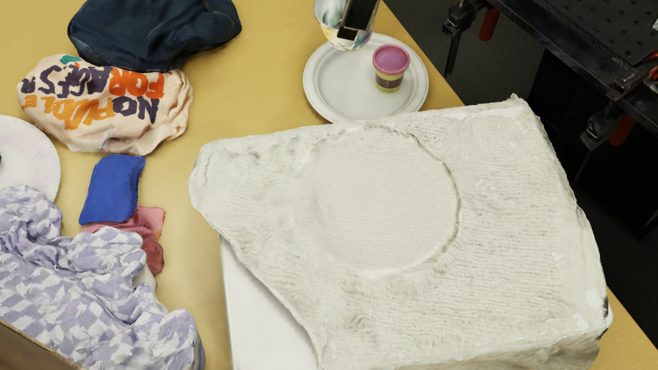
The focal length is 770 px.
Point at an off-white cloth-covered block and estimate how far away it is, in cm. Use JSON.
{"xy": [369, 200], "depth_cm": 80.7}
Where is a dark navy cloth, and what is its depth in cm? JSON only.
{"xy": [167, 7], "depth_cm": 106.0}
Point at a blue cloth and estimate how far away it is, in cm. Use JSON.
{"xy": [111, 177], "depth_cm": 97.5}
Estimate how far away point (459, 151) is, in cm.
84.1
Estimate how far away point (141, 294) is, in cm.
81.5
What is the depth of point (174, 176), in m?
1.003
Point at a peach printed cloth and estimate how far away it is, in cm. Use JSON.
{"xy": [153, 111], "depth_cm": 102.9}
